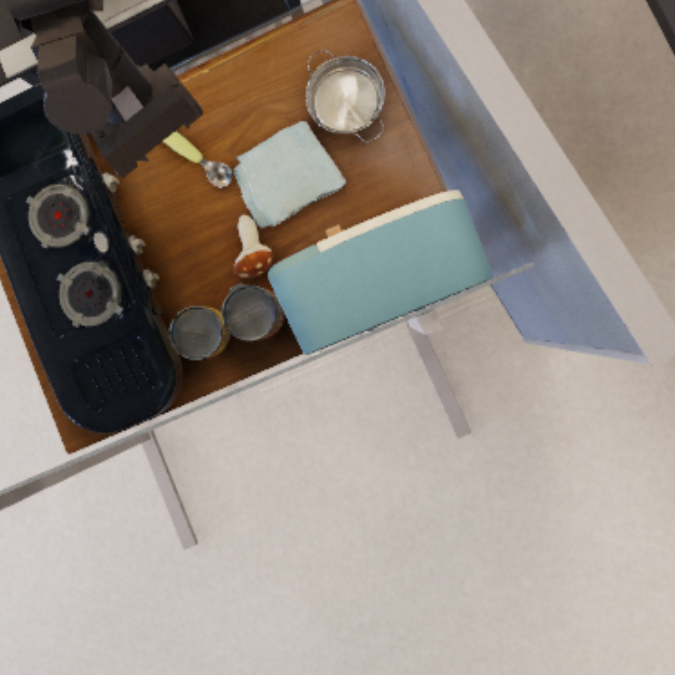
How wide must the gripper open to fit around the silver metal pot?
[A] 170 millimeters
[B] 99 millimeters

[B] 99 millimeters

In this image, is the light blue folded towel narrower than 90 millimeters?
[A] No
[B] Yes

[A] No

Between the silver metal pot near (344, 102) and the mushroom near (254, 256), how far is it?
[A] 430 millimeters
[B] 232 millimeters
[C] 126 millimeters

[B] 232 millimeters

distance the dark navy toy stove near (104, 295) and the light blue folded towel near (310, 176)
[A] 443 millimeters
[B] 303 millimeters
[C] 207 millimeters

[B] 303 millimeters

